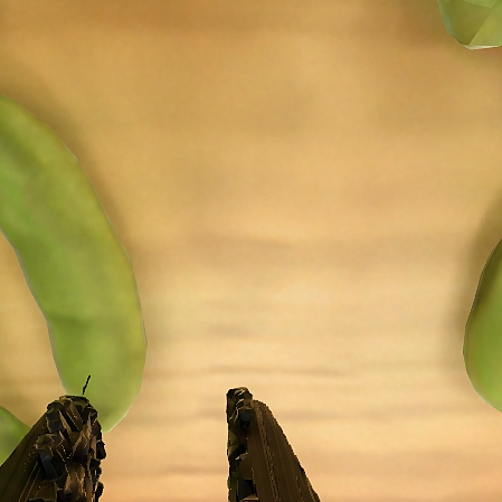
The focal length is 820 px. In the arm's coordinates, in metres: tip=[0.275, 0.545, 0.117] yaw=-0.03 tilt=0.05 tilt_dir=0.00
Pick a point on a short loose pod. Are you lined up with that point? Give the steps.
Short loose pod: pixel (501, 321)
Going straight down, the gripper lands at: (161, 319)
Offset right in the image ≈ 0.048 m
Offset up in the image ≈ 0.004 m
Image right, in the arm's axes = (cos(yaw), sin(yaw)) = (cos(-0.03), sin(-0.03)) = (1.000, -0.030)
Image up, in the arm's axes = (-sin(yaw), cos(yaw)) = (0.030, 1.000)
Move = offset right × image right + offset up × image up = 0.048 × (1.000, -0.030) + 0.004 × (0.030, 1.000) = (0.048, 0.003) m
Target = tip + move = (0.275, 0.545) + (0.048, 0.003) = (0.323, 0.548) m
Distance to move = √(0.048² + 0.003²) = 0.048 m
Lined up (within 0.02 m)? 0.048 ≥ 0.02, so no
